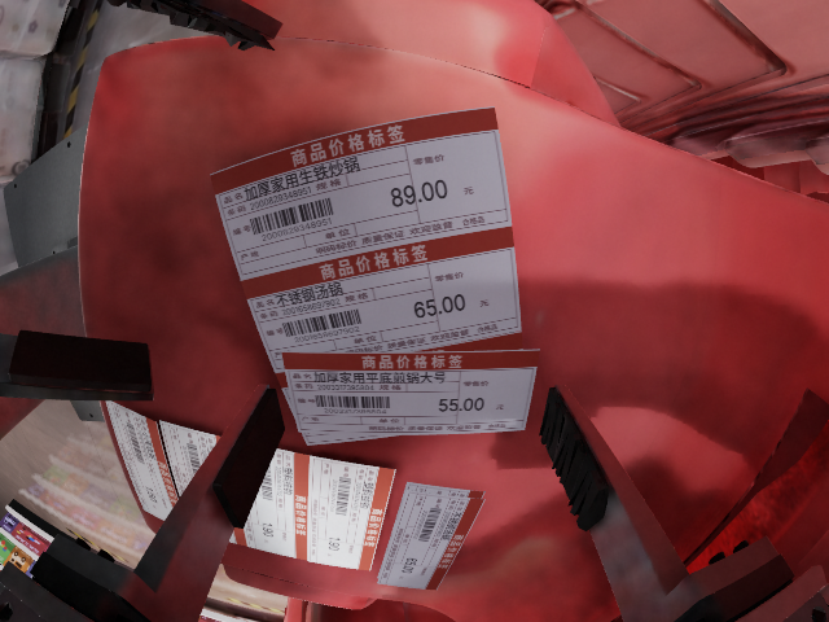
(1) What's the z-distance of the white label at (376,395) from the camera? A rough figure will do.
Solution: Approximately 13 cm
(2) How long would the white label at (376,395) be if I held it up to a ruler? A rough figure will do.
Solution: Approximately 9 cm
